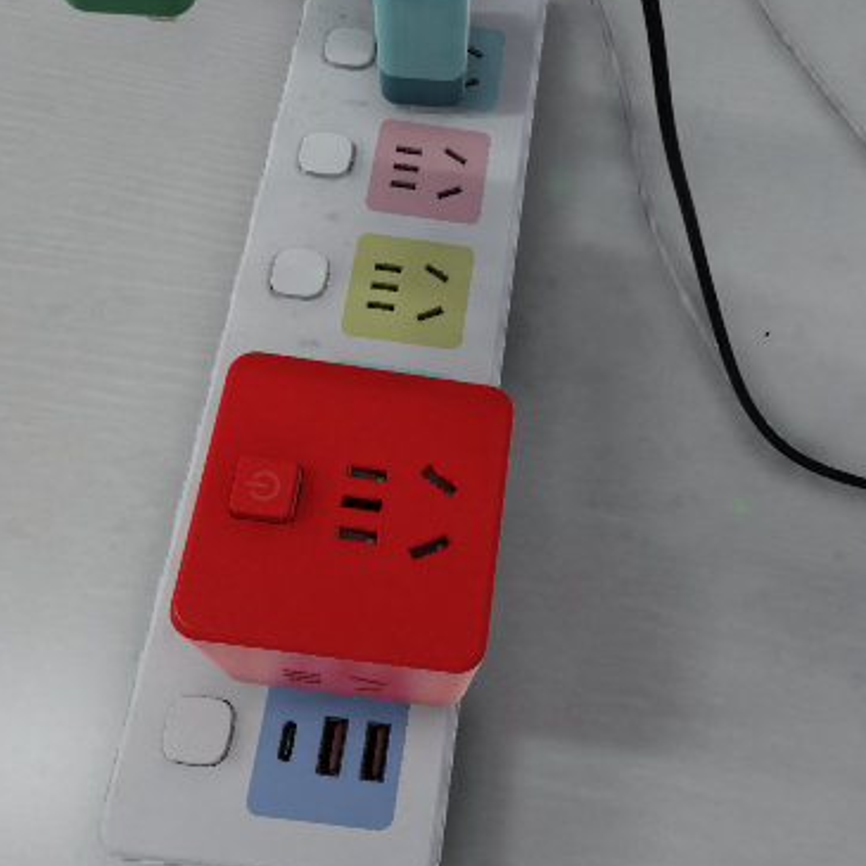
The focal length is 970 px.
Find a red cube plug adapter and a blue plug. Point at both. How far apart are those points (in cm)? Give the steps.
Red cube plug adapter: at (342, 527), depth ≈ 18.8 cm
Blue plug: at (411, 72), depth ≈ 28.4 cm
Difference in the image plane ≈ 12.5 cm
Depth difference = 28.4 - 18.8 = 9.6 cm
Total distance = √(difference in the image plane² + depth difference²) = √(12.5² + 9.6²) = 15.8 cm
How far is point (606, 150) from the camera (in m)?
0.335
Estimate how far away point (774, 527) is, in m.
0.288
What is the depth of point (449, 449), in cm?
19.5
